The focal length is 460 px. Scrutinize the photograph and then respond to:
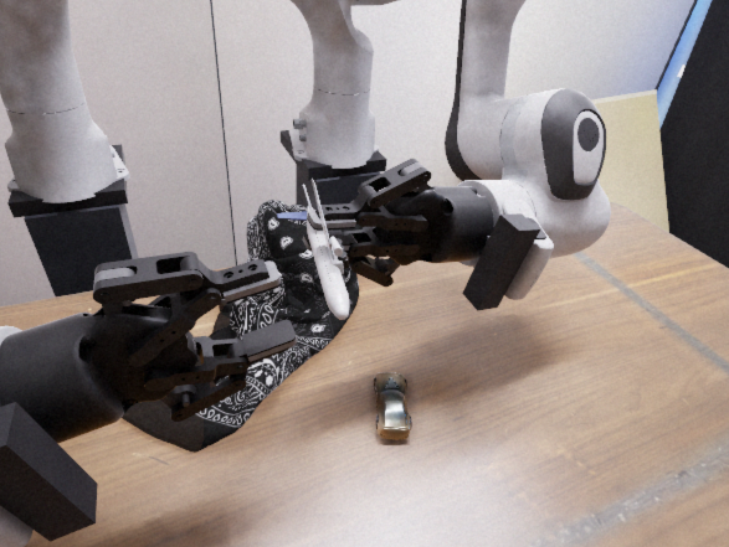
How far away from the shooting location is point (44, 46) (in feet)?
2.002

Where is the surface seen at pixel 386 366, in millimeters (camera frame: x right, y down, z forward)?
(25, 108, 545)

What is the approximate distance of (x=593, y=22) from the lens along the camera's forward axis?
1.650 meters

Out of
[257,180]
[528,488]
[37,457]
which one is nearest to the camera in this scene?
[37,457]

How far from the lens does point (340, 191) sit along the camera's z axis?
944mm

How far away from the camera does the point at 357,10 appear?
4.222 feet

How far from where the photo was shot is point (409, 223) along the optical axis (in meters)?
0.413

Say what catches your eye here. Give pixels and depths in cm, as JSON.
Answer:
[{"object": "toy car", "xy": [396, 408], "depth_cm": 47.4}, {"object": "toy airplane", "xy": [339, 299], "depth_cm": 31.9}]

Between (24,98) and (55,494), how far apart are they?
0.634 metres

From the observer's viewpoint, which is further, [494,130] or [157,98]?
[157,98]

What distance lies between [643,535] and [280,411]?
348 mm

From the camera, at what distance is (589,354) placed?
592mm

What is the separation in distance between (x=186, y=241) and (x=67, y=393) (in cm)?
131.0

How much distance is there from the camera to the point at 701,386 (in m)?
0.567

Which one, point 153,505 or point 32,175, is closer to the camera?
point 153,505

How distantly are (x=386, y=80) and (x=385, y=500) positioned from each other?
1.313m

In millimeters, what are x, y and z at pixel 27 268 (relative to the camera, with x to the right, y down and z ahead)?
(-995, -15, 1327)

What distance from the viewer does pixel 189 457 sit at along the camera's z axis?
43.4 centimetres
